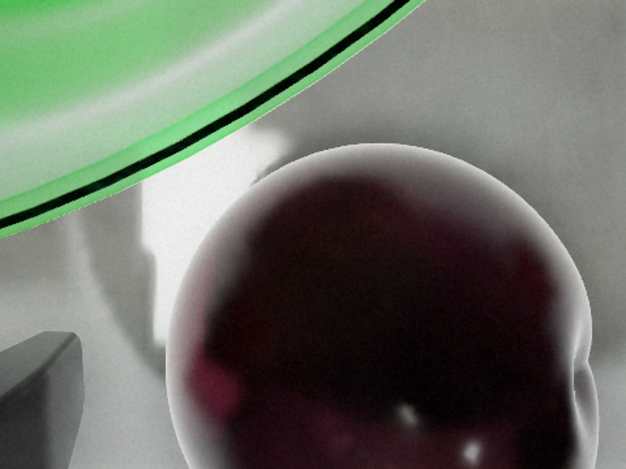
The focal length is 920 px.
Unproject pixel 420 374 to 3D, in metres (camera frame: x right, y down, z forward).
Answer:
(0.010, 0.013, 0.086)

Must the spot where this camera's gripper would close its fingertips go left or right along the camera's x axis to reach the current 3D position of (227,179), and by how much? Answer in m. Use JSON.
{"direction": "left", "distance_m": 0.021}

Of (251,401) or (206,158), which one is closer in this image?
(251,401)

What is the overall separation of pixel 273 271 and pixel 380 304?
1.2 cm

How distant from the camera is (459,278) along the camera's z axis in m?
0.089

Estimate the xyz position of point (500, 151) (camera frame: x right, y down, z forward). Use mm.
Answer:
(27, -12, 133)

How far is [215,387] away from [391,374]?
0.020 metres

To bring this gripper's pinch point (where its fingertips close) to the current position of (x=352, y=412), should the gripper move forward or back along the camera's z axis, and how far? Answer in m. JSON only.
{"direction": "back", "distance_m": 0.022}

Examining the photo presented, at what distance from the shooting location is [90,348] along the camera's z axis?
13.7 cm

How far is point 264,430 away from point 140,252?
5.1cm

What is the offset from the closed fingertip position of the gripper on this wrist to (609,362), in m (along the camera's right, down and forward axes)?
(0.036, 0.001, 0.028)

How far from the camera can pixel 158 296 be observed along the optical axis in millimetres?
136

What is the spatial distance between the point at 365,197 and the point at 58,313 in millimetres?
62

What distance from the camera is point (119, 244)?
13.5 cm

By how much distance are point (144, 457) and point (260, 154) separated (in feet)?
0.161

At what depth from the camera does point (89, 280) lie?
0.136 m

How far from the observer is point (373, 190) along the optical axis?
9.5 cm

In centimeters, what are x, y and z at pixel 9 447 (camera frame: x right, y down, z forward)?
(-2.8, 2.0, 8.6)

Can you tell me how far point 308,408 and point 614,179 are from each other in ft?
0.222

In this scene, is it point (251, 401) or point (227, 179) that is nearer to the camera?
point (251, 401)

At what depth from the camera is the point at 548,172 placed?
13.4cm

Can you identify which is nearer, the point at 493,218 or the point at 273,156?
the point at 493,218

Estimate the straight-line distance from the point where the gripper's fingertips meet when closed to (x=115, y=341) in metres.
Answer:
0.047

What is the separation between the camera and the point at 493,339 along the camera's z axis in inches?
3.44

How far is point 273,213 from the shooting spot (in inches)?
3.86
